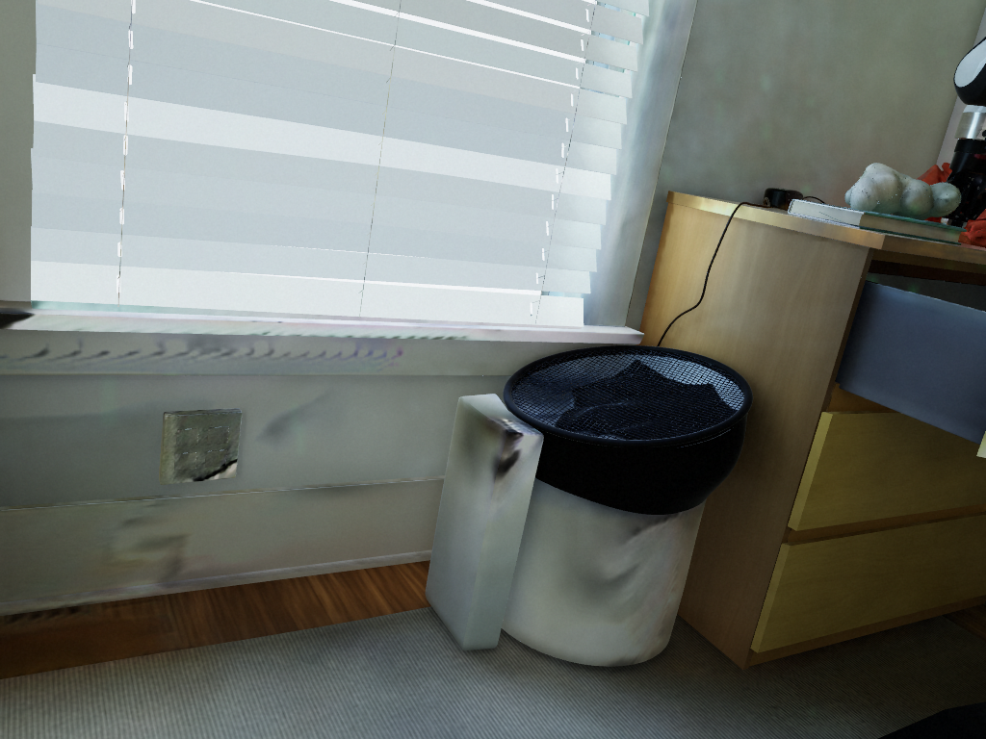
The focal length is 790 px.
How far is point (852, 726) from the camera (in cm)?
126.8
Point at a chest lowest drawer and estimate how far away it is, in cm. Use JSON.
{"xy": [841, 571], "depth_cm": 138.4}
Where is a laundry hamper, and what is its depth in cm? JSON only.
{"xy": [614, 609], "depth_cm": 126.0}
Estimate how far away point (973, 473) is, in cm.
150.2
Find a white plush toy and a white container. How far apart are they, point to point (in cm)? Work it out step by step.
White plush toy: pixel (881, 189), depth ~ 127.6 cm
White container: pixel (473, 548), depth ~ 125.3 cm
Gap across the image ~ 87.4 cm
Depth gap = 127.6 - 125.3 = 2.3 cm
Total distance = sqrt(gap across the image**2 + depth gap**2) = sqrt(87.4**2 + 2.3**2) = 87.4 cm
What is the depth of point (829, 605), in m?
1.40
